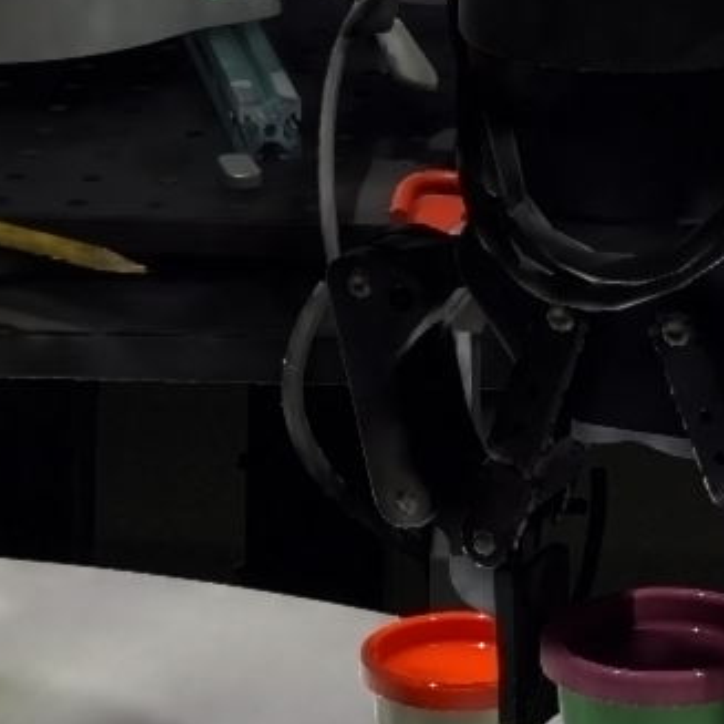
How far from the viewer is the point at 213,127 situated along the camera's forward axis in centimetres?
146.7

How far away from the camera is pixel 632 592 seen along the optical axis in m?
0.943

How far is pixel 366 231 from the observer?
1.373 m

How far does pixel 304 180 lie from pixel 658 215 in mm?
563

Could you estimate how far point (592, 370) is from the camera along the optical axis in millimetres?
900

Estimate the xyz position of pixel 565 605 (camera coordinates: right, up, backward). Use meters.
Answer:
(0.043, -0.052, -0.943)

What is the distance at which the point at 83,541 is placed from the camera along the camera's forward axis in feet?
4.870

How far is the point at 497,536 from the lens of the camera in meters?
0.919

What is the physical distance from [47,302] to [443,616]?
10.83 inches

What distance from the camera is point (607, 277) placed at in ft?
2.579

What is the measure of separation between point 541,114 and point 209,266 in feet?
1.803

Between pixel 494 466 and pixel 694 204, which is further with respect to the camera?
pixel 494 466

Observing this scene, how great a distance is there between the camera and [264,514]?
2.521 metres

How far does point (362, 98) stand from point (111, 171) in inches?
4.37

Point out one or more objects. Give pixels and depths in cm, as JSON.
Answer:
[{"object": "yellow pencil", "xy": [34, 242], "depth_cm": 134.0}]

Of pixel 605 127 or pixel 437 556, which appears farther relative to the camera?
pixel 437 556

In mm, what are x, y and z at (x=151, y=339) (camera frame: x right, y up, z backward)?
(-63, 7, -1345)

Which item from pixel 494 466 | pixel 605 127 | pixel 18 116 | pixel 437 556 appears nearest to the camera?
pixel 605 127
